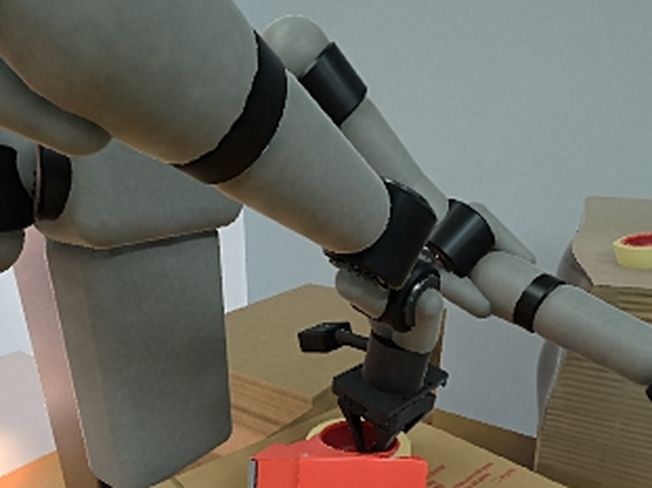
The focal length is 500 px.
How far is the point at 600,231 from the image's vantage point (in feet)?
4.07

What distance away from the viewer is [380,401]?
0.41 metres

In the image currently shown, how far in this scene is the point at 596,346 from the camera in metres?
0.49

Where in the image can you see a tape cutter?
(640, 248)

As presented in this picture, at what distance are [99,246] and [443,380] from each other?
13.01 inches

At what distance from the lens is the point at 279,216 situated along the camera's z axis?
0.876ft

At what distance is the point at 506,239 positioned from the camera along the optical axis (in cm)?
59.9

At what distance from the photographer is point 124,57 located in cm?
16.6

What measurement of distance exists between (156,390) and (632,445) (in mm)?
860

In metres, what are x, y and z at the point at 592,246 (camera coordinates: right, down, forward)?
(0.554, 0.035, 1.103)

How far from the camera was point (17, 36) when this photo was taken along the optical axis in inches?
6.29

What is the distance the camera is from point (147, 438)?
48.1cm

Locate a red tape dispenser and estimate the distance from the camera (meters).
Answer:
(305, 478), 0.381 meters

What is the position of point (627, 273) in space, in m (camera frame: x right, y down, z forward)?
(0.524, 0.075, 0.911)
